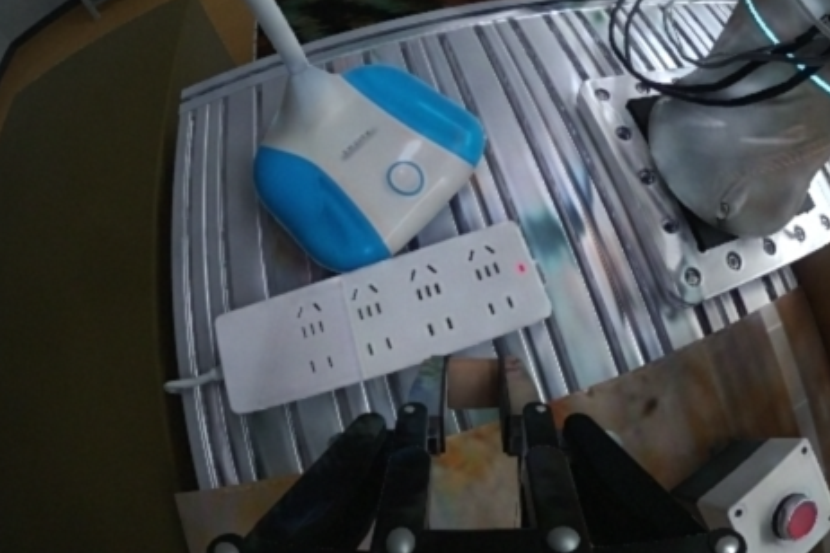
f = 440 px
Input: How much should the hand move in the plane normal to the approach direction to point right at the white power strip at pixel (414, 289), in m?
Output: 0.037 meters left and 0.018 meters down
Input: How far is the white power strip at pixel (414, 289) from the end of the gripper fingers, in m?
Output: roughly 0.126 meters
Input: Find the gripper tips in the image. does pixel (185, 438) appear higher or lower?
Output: lower
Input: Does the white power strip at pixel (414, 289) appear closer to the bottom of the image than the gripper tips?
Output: no
